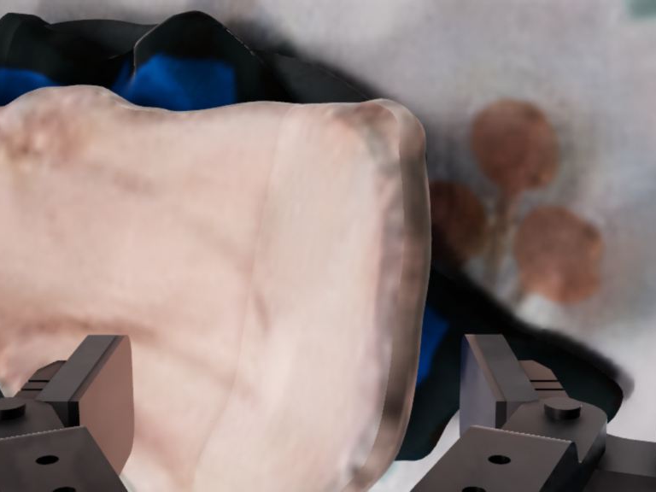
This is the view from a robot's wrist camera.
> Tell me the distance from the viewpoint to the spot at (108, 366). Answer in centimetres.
17.0 centimeters
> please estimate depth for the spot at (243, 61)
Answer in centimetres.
23.9 centimeters
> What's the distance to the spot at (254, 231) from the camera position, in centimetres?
21.5 centimeters
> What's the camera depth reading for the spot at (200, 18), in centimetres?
24.5 centimeters
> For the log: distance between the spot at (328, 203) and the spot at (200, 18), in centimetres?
7.7 centimeters
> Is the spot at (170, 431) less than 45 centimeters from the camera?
Yes
